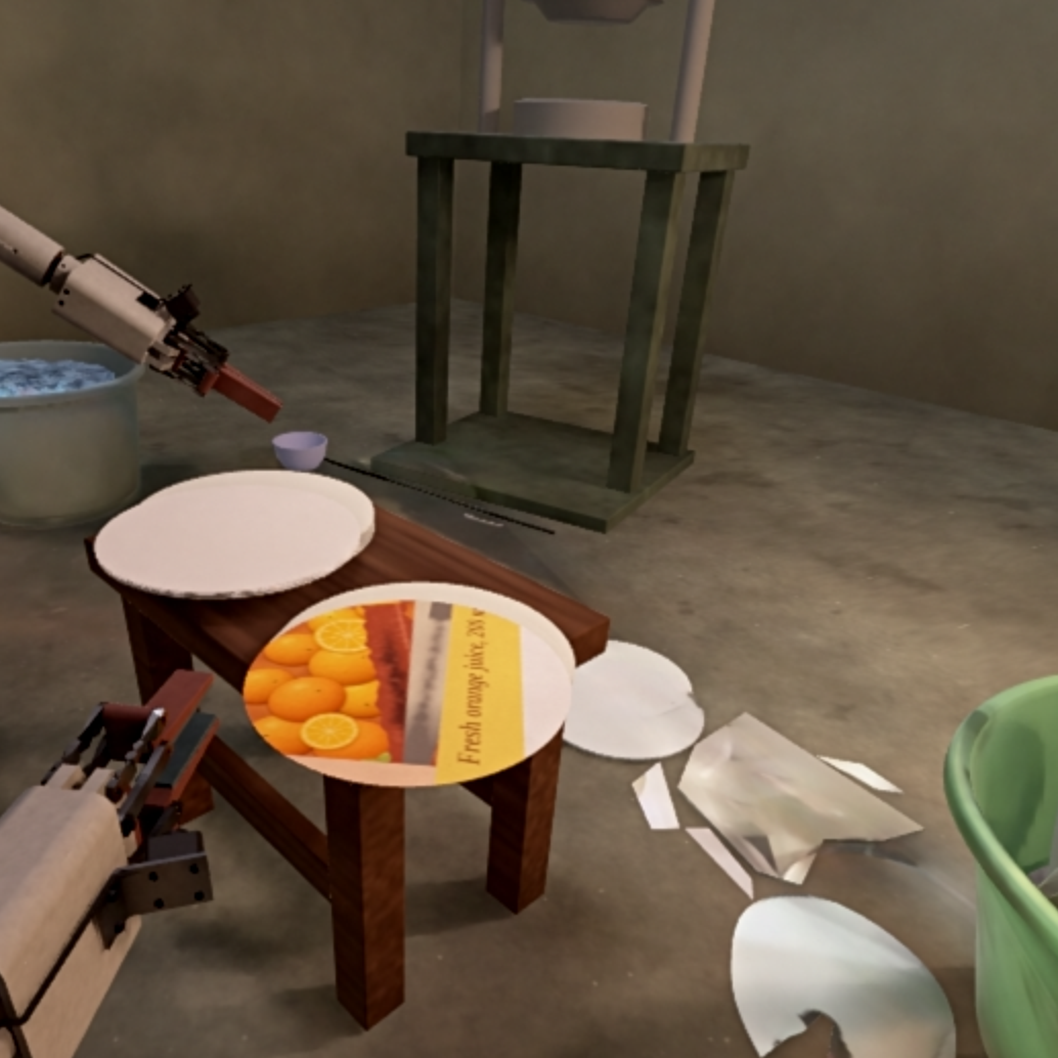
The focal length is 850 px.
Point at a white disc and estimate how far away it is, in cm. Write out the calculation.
Location: (211, 553)
Opposite edges: (96, 551), (359, 527)
Span in pixels = √((359 − 96)² + (551 − 527)²) = 264 px
True span ≈ 20.2 cm
Distance = focal length × true span / span in pixels = 850 × 20.2 / 264 = 65.0 cm
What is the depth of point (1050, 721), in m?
0.655
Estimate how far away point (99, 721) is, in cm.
38.8
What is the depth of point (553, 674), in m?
0.549
